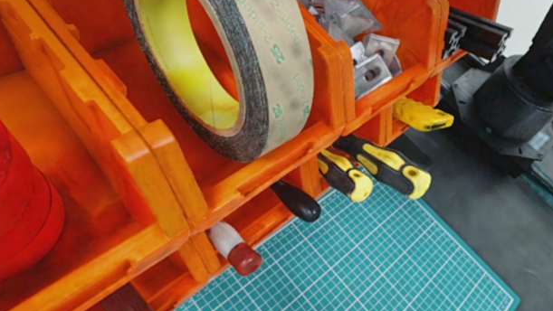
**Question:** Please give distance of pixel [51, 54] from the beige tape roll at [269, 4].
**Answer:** roughly 89 millimeters

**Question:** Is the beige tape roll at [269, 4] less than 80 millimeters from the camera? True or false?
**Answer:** false

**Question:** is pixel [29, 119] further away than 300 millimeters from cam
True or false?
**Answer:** false

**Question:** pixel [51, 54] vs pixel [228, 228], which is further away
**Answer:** pixel [228, 228]

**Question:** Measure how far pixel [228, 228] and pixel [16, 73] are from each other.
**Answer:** roughly 152 millimeters

